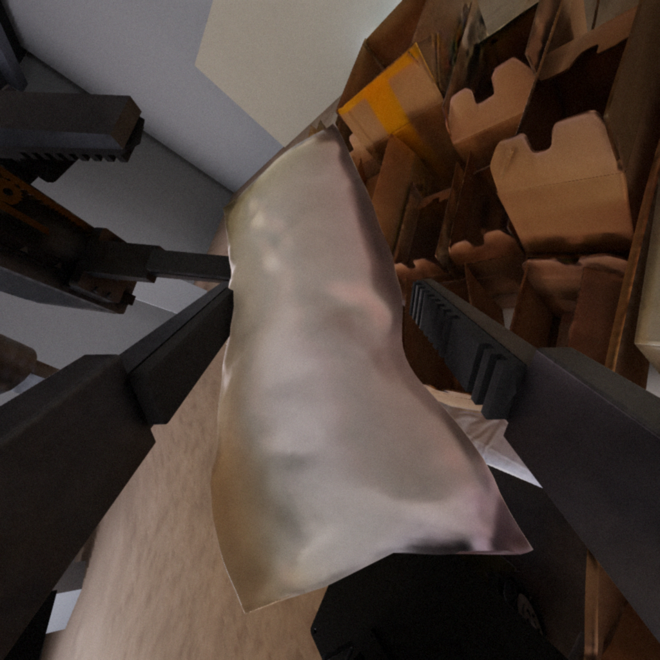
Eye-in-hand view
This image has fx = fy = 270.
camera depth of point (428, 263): 409mm
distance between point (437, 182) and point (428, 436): 687mm
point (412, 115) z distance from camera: 474mm
